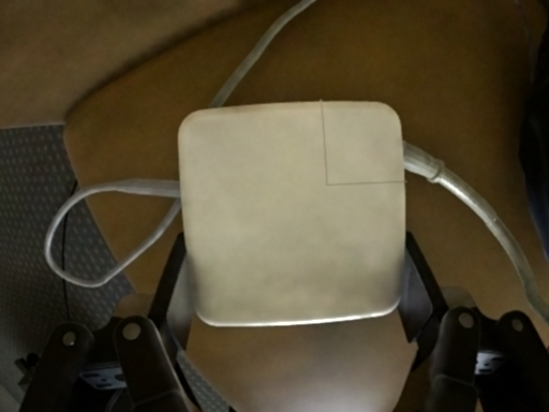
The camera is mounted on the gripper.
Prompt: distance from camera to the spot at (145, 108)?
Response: Maybe 138 millimeters.

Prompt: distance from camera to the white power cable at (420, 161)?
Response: Maybe 89 millimeters.

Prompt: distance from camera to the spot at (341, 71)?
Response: Maybe 130 millimeters.

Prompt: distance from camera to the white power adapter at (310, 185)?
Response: Maybe 83 millimeters.

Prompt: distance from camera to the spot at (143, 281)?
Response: Maybe 156 millimeters.

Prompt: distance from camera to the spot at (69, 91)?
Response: Maybe 121 millimeters.

